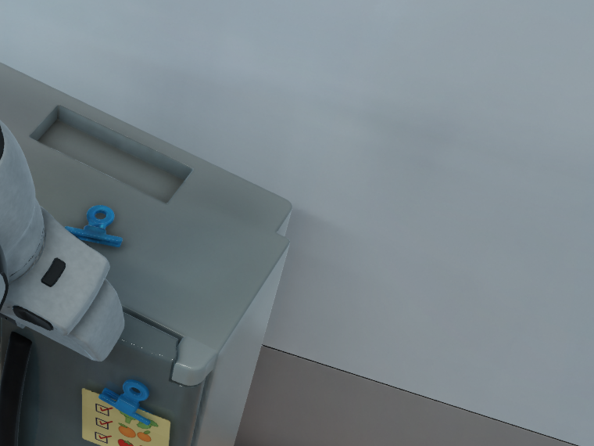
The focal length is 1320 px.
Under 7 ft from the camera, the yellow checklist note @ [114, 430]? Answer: Yep.
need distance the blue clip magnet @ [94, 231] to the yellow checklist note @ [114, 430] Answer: 0.6 ft.
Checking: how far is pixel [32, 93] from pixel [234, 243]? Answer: 0.8 ft.
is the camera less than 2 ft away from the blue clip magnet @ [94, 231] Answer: Nope.
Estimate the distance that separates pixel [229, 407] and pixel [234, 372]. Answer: 0.3 ft.
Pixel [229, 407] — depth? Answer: 4.3 ft.
